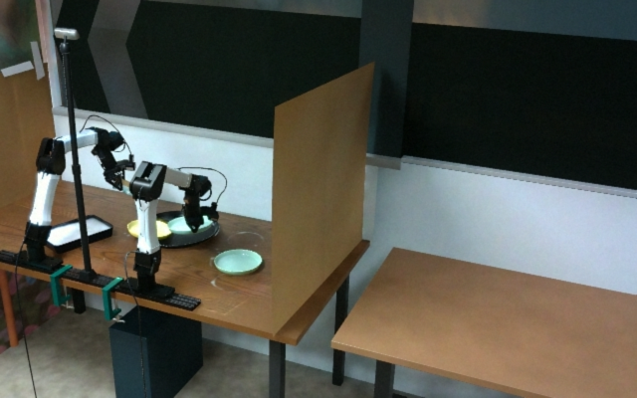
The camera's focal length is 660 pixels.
Q1. which is nearer, the pale green plate at pixel (173, 224) or the point at (313, 114)
Answer in a sentence.
A1. Of the pale green plate at pixel (173, 224) and the point at (313, 114), the shallower in depth is the point at (313, 114).

Q2. Please verify whether the lens is less than 1.2 m from the point at (181, 86). Write 1 for yes and 0 for no.
A2. 0

Q3. Distance of the point at (181, 86) relative to the pale green plate at pixel (173, 224), in m? Answer in a sentence.
A3. The estimated distance from the point at (181, 86) to the pale green plate at pixel (173, 224) is 0.65 m.

Q4. What is the distance between the camera and the point at (248, 91), in m? Tell me briefly.
A4. The camera depth at the point at (248, 91) is 2.85 m.

Q5. Camera-wise, the point at (394, 294) or the point at (142, 13), which is closer? Answer in a sentence.
A5. Depth-wise, of the point at (394, 294) and the point at (142, 13), the nearer is the point at (394, 294).

Q6. From this vantage point, how far off is the point at (334, 249), in m? Answer in a sentence.
A6. Along the camera's viewing axis, the point at (334, 249) is 2.56 m out.

